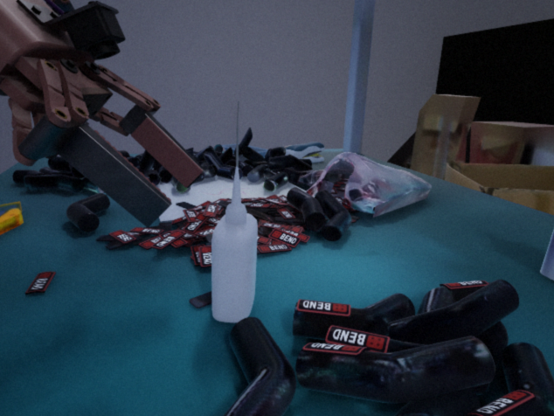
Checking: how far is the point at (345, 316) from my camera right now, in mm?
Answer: 242
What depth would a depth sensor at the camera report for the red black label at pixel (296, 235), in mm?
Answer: 417
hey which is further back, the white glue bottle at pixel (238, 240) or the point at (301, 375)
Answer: white glue bottle at pixel (238, 240)
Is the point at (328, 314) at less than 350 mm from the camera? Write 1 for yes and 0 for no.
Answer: 1
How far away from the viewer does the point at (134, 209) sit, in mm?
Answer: 221
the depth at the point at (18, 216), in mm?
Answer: 447
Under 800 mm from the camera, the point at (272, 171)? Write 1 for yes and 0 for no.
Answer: 1
